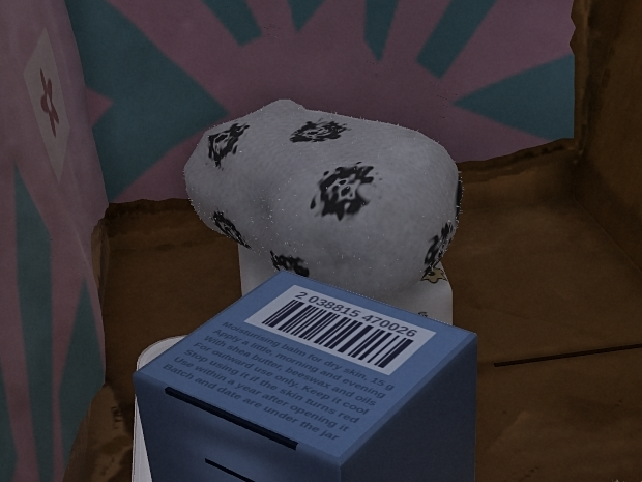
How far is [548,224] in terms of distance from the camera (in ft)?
0.959

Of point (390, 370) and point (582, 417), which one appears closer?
point (390, 370)

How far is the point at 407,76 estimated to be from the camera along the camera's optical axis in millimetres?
285

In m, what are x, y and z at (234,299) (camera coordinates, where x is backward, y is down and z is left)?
(-0.268, 0.015, 0.022)

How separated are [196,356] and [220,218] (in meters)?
0.093

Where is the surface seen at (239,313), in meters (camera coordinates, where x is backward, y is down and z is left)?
(-0.164, 0.011, 0.012)

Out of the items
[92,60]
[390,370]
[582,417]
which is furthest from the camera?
[92,60]

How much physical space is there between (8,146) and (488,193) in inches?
6.02

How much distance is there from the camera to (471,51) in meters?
0.285

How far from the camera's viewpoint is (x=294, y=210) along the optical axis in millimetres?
217

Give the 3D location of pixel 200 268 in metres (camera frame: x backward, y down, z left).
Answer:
(-0.283, 0.007, 0.032)

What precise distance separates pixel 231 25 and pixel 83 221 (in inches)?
2.63

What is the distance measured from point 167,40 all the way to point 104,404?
96mm

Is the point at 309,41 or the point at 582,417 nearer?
the point at 582,417

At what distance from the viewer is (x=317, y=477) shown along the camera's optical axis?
135 mm

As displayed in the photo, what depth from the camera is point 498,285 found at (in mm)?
266

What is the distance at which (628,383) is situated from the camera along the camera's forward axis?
0.228 metres

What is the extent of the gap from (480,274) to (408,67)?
0.058m

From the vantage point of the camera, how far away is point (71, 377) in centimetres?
19.7

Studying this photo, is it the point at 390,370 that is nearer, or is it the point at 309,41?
the point at 390,370

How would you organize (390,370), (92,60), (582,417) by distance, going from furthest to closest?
(92,60) > (582,417) > (390,370)

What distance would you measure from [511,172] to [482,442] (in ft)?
0.349

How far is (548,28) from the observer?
285 mm
